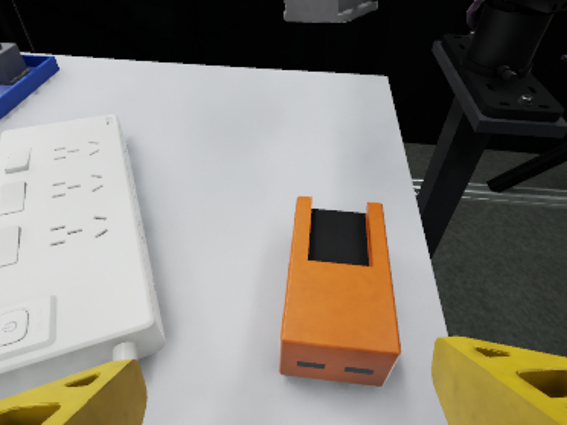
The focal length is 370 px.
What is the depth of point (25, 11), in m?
1.19
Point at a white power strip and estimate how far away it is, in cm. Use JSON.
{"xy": [32, 320], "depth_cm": 17.1}
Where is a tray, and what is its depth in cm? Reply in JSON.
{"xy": [43, 67], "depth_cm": 39.9}
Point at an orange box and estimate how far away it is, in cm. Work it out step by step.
Position in the image: (358, 288)
Endpoints: (286, 284), (394, 296)
Span in the image = sqrt((394 - 286)**2 + (296 - 284)**2) = 109 px
True span ~ 5.1 cm
Distance = focal length * true span / span in the image = 370 * 5.1 / 109 = 17.3 cm
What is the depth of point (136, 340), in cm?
17.8
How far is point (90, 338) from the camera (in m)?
0.17
